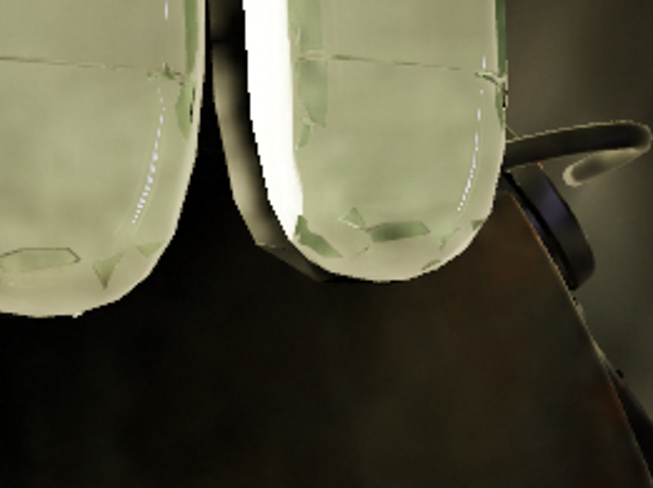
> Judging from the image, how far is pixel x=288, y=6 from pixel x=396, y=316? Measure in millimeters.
approx 40 mm
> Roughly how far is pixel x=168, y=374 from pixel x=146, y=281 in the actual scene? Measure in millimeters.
About 9 mm.
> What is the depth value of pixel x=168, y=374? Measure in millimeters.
Its depth is about 93 mm.
